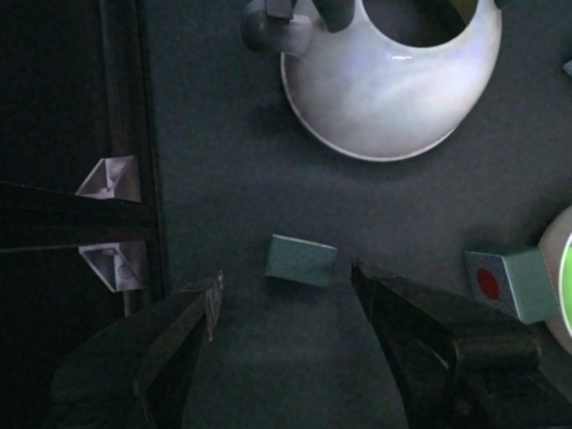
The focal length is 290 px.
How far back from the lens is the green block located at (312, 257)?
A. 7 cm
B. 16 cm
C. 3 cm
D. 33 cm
B

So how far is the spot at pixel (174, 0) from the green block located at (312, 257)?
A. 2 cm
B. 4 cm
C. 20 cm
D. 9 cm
C

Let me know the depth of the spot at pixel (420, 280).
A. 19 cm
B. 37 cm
A

